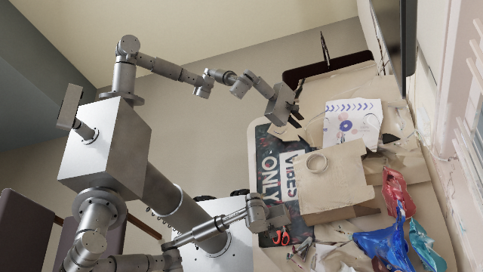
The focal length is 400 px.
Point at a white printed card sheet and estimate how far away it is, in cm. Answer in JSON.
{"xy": [357, 109], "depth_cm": 172.0}
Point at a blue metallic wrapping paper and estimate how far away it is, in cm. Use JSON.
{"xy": [393, 242], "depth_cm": 131.9}
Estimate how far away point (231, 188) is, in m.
2.65
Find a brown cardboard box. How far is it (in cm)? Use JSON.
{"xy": [315, 200], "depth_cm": 147.3}
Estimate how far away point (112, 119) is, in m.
1.32
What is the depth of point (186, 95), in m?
3.26
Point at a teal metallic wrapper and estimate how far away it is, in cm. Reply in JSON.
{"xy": [430, 255], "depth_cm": 115.5}
